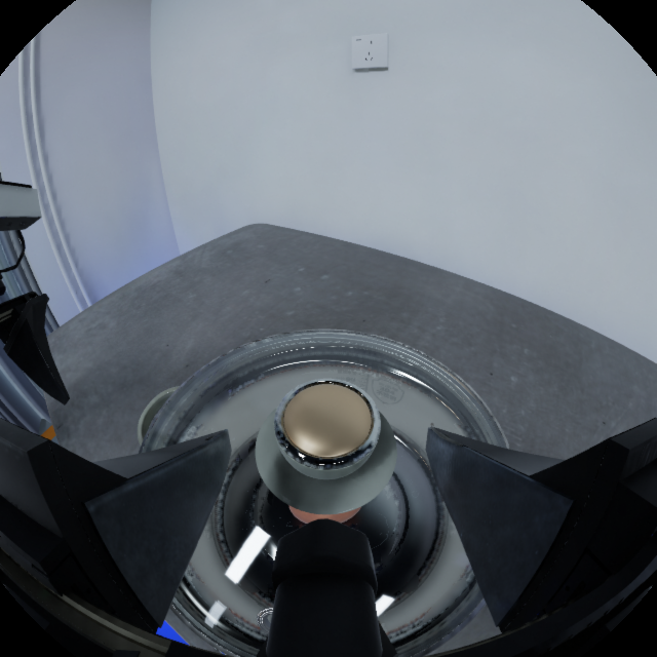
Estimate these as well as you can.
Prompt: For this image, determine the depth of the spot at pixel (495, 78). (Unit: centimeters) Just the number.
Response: 32.2

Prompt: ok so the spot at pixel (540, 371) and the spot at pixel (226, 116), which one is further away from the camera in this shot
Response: spot at pixel (226, 116)

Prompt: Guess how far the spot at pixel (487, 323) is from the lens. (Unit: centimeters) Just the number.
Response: 46.7

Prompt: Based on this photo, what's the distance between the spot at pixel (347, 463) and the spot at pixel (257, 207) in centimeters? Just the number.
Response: 92.2

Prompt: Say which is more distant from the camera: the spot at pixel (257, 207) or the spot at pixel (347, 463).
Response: spot at pixel (257, 207)

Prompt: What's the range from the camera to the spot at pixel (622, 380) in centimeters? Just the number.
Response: 33.3

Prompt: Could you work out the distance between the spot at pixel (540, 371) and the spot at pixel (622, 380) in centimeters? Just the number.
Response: 22.7

